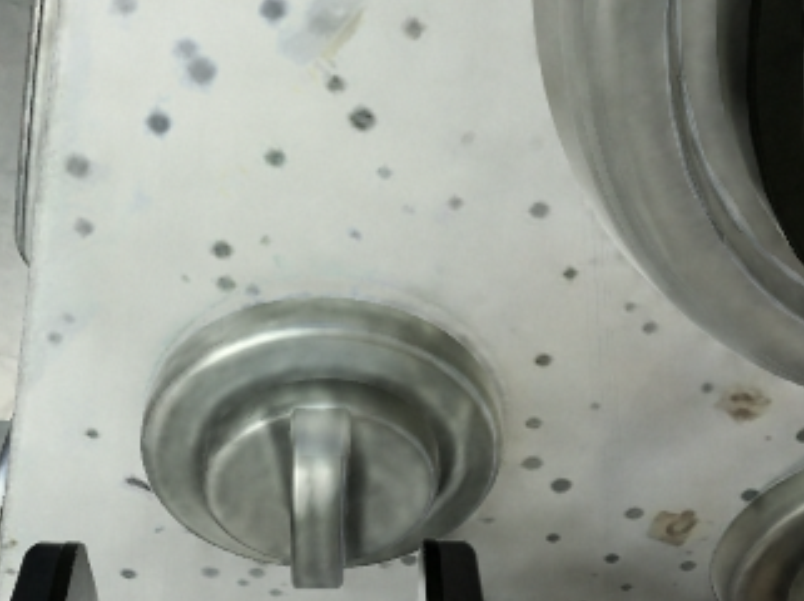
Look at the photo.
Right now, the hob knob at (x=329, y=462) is 18 millimetres from the gripper tips.
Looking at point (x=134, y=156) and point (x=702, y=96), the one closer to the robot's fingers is point (x=134, y=156).
